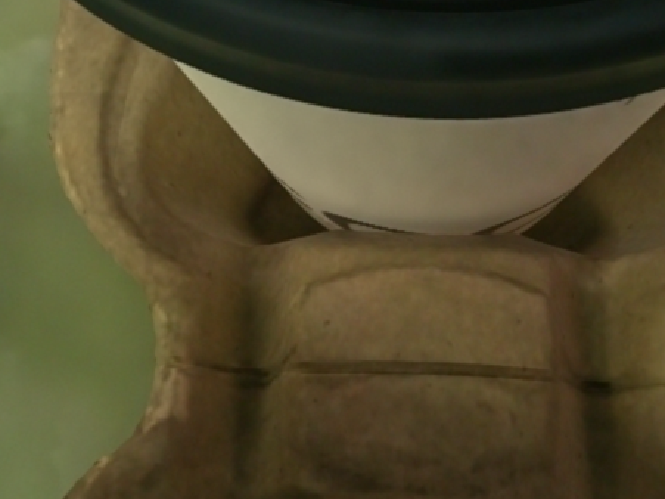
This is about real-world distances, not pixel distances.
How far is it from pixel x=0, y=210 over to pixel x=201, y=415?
72 mm
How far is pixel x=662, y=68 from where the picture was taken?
65 mm
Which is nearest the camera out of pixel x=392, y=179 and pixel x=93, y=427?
pixel x=392, y=179
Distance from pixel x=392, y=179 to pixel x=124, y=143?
49 mm
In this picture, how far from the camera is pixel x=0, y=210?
184 mm
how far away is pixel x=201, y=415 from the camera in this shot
134 mm
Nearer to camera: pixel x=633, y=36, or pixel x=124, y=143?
pixel x=633, y=36
